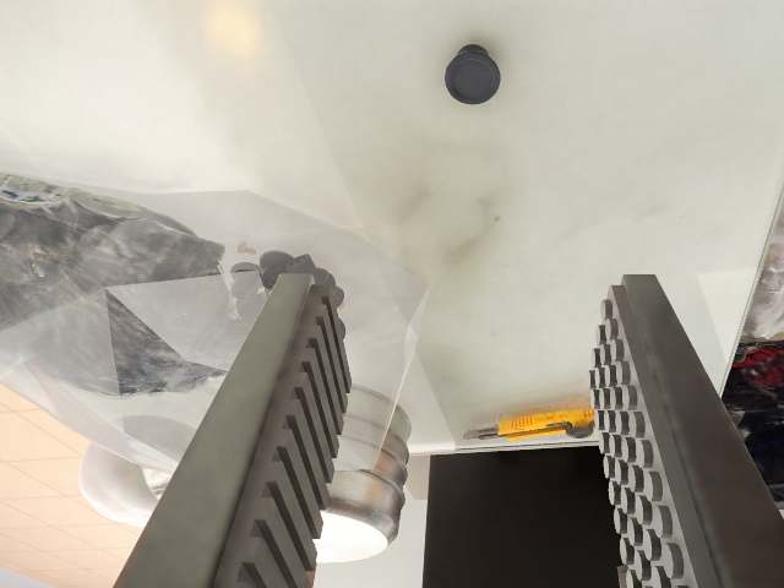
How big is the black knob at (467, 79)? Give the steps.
Actual size ≈ 2.4 cm
Edge pixels: (449, 93), (493, 60)
Apparent size = √((493 - 449)² + (93 - 60)²) = 55 px
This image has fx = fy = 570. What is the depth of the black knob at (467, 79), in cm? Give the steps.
Distance = focal length × actual size / apparent size = 570 × 2.4 / 55 = 24.9 cm
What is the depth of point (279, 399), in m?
0.067
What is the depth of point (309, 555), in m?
0.071
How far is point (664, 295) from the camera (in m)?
0.079
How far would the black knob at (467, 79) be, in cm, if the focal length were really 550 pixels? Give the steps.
Distance = focal length × actual size / apparent size = 550 × 2.4 / 55 = 24.0 cm
